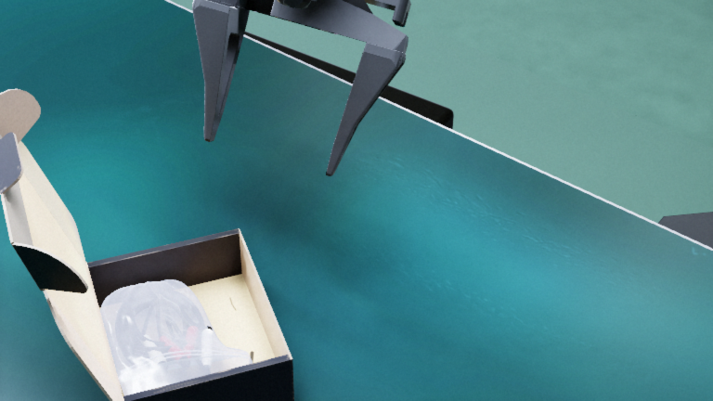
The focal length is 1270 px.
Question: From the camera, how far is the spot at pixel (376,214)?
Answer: around 31.7 inches

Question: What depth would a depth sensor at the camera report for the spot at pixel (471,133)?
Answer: around 86.8 inches

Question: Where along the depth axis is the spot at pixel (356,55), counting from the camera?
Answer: around 93.5 inches

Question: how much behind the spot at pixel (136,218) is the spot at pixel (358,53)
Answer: around 62.1 inches

